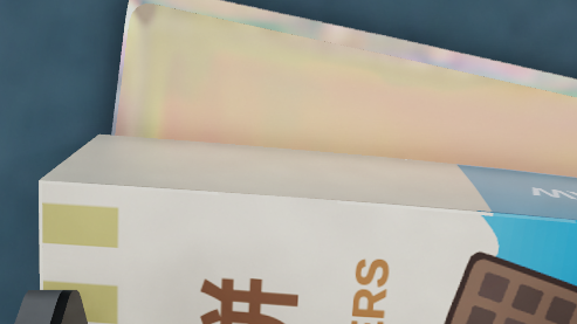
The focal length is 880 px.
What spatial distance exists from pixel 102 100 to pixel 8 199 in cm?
3.5

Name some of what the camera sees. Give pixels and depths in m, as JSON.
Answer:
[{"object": "beige spiral notebook", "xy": [171, 95], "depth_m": 0.209}]

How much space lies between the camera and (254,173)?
18.3 centimetres

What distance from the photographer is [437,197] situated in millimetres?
174

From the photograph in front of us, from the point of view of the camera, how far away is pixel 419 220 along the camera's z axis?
0.547ft

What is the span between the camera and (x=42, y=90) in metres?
0.22

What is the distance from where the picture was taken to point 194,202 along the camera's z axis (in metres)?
0.17

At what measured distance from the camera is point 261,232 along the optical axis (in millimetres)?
168

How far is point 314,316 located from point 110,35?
88mm

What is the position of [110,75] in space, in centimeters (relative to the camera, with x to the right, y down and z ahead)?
(-4.3, -2.1, 21.6)

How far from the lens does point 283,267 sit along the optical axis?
169mm

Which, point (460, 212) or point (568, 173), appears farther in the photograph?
point (568, 173)

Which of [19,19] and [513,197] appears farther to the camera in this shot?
[19,19]

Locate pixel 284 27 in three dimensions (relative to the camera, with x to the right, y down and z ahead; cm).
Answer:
(-0.1, -3.1, 20.5)

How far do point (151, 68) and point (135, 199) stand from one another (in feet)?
0.16

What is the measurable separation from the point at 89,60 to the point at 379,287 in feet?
0.31

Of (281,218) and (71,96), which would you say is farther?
(71,96)

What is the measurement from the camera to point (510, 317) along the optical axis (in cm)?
17.0
